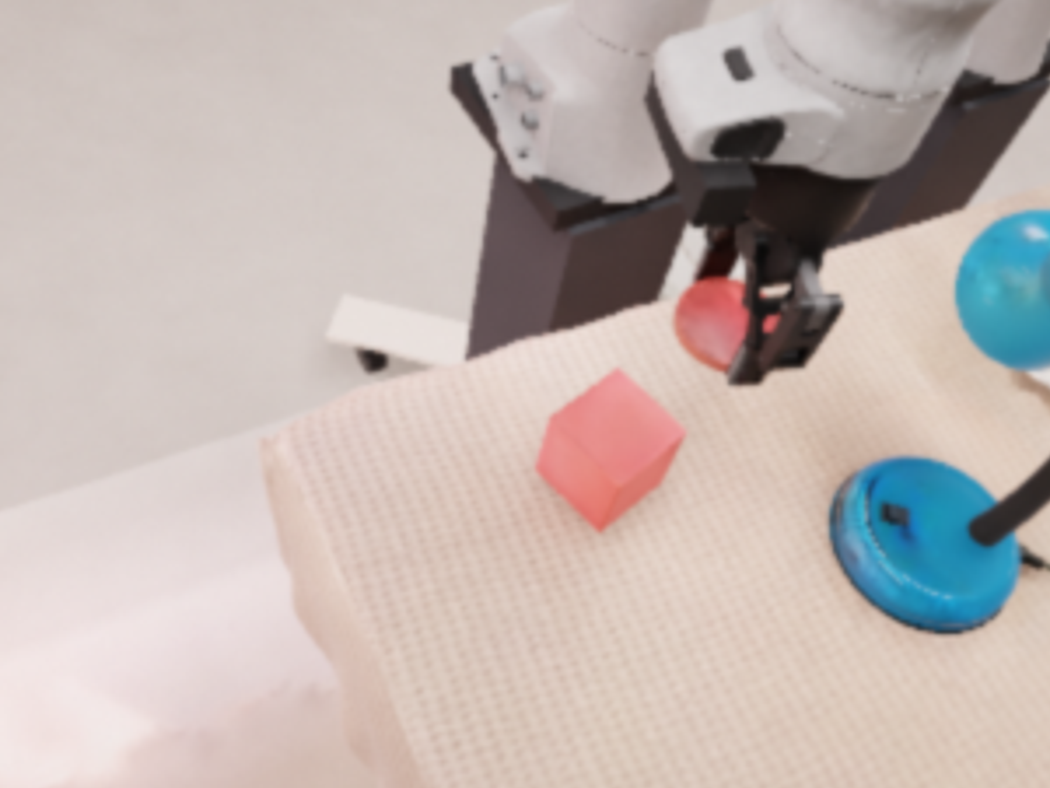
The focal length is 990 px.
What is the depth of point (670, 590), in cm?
70.6
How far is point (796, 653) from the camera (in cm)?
69.5
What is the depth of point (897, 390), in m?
0.835
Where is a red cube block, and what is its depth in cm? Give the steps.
Pixel: (589, 464)
Edge pixels: (560, 495), (654, 401)
Span in the image = √((654 - 560)² + (495 - 401)²) = 133 px
Physical span ≈ 9.7 cm
Distance = focal length · physical span / span in the image = 990 · 9.7 / 133 = 72.2 cm
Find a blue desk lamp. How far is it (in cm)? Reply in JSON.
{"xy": [950, 530], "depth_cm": 73.4}
